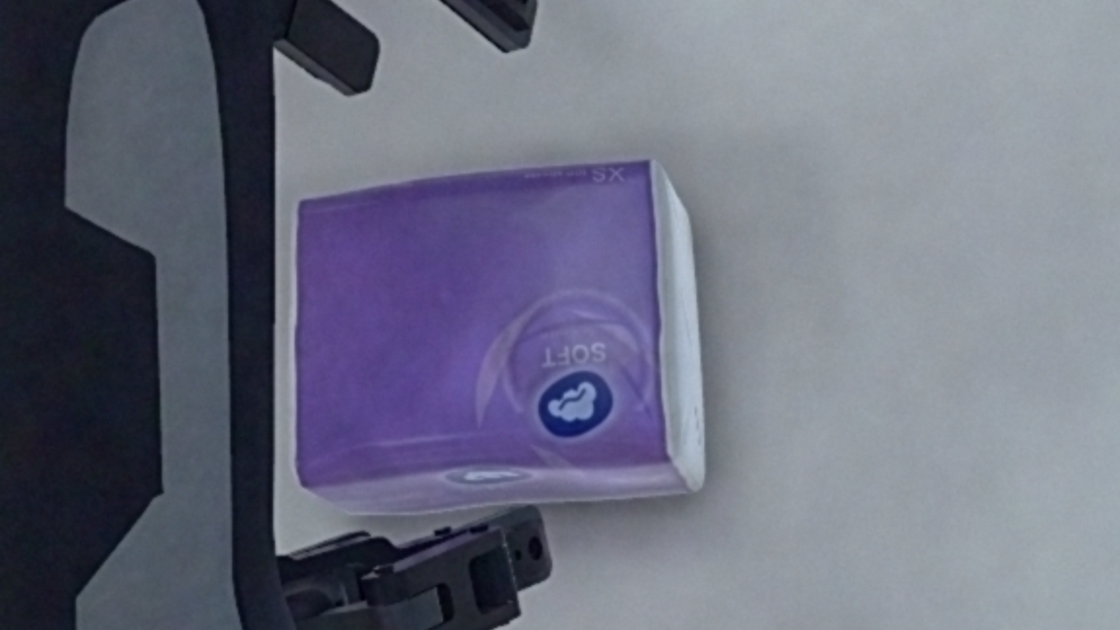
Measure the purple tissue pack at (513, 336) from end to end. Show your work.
True span ~ 13.0 cm
Endpoints: (289, 354), (698, 323)
Span in the image = sqrt((698 - 289)**2 + (354 - 323)**2) = 410 px
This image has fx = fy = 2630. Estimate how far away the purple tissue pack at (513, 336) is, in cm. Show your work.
Depth = focal length * true span / span in the image = 2630 * 13.0 / 410 = 83.4 cm
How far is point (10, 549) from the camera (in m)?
0.41
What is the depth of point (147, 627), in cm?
43.5
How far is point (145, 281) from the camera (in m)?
0.40
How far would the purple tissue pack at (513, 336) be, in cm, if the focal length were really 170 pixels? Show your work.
Depth = focal length * true span / span in the image = 170 * 13.0 / 410 = 5.4 cm
